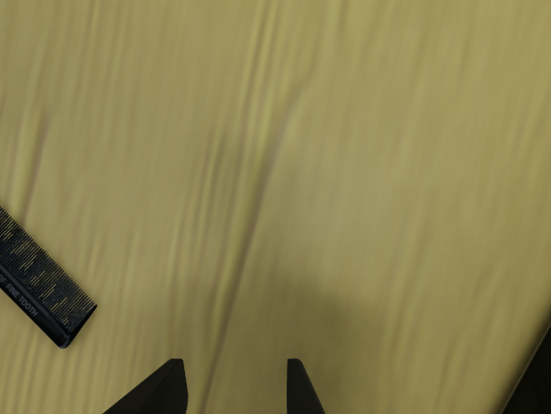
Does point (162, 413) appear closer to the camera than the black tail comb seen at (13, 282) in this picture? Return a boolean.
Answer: true
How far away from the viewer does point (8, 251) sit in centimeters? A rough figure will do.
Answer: Depth: 16 cm.
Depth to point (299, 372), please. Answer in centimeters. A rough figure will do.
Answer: Maybe 7 cm.
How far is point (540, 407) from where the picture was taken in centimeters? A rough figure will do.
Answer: Estimated at 12 cm.
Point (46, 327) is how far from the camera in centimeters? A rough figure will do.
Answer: I'd estimate 16 cm.
